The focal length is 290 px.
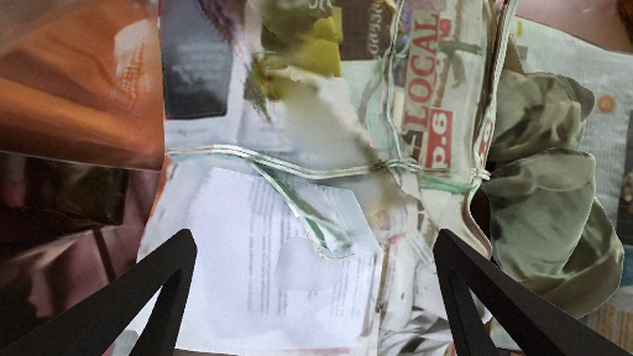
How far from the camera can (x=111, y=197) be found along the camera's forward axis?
105.3 centimetres

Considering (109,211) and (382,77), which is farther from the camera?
(109,211)

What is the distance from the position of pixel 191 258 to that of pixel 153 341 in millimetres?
30

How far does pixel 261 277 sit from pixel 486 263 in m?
0.206

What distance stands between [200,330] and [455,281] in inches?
9.45

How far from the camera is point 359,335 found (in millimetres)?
274

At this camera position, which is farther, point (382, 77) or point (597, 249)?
point (597, 249)

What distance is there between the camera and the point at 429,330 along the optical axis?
27.2 cm

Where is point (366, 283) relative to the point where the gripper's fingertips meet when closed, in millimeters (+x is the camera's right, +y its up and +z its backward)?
(46, -71, -144)

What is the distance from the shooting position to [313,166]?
260 mm

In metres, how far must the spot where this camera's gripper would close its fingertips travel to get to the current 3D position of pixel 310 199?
0.137

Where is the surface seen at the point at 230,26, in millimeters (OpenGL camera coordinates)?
(-88, 155, -298)

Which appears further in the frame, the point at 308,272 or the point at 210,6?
the point at 210,6

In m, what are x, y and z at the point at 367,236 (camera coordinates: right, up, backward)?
(0.045, -0.052, -0.258)

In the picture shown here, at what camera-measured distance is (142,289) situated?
0.282 ft

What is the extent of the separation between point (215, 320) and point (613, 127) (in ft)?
1.681

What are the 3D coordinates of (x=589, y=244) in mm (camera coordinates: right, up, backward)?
(299, -72, -319)

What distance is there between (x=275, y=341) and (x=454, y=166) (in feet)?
0.745

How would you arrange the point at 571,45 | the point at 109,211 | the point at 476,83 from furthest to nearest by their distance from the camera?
the point at 109,211
the point at 571,45
the point at 476,83

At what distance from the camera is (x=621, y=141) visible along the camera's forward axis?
1.194ft

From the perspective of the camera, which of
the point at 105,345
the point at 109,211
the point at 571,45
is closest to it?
the point at 105,345

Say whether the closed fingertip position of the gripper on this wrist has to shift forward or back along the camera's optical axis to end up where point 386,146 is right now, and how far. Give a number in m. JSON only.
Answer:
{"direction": "forward", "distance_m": 0.145}

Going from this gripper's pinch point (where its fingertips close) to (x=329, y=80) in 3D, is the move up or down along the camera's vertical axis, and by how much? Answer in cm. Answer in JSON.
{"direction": "up", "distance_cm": 11.4}

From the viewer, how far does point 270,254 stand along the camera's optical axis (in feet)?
0.849

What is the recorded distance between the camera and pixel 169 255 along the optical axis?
0.329 feet

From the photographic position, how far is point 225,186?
0.263m

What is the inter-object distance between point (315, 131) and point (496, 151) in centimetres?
20.2
